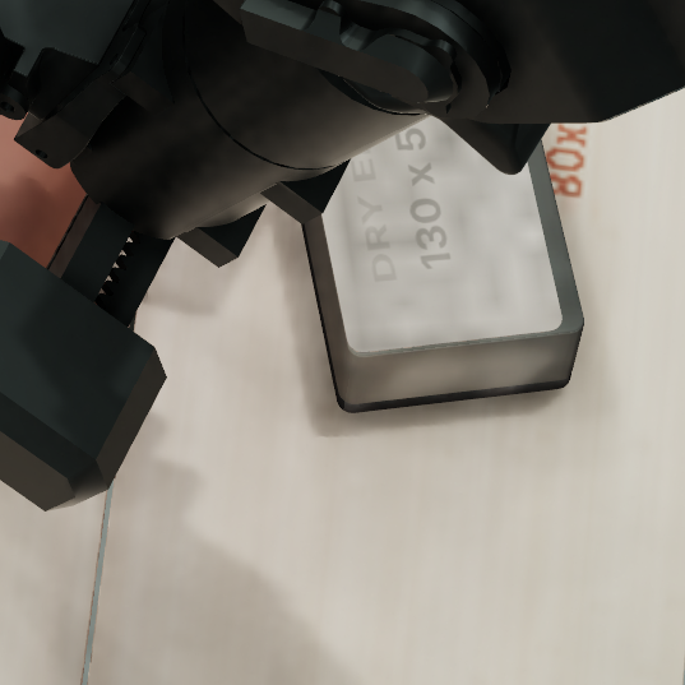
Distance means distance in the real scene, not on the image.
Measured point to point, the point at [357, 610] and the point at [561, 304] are 0.10m apart.
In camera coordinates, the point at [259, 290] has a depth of 1.44m.
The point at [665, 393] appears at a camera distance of 1.43m.
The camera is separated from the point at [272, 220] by 1.45m.
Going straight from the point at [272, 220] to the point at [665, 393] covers 0.11m.
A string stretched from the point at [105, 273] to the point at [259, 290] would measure 0.15m.
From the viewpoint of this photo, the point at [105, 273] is 1.29m away.
